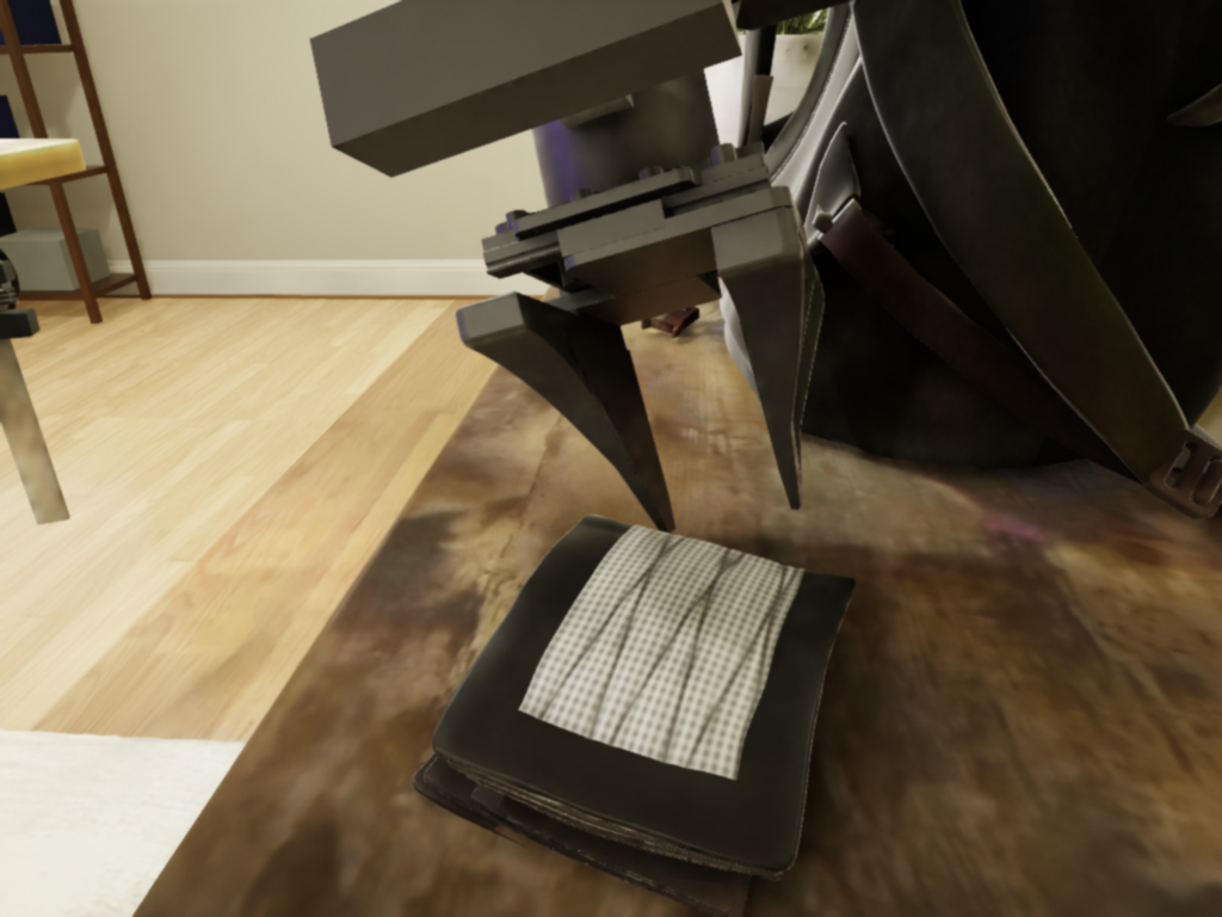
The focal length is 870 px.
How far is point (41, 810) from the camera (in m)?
1.182
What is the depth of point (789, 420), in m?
0.273
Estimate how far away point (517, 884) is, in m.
0.199
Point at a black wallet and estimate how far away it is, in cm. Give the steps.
Pixel: (670, 720)
Opposite edges: (468, 670), (810, 753)
Apparent size = √((810 - 468)² + (753 - 670)²) = 352 px
Actual size ≈ 8.7 cm
Distance from the camera = focal length · actual size / apparent size = 870 · 8.7 / 352 = 21.5 cm
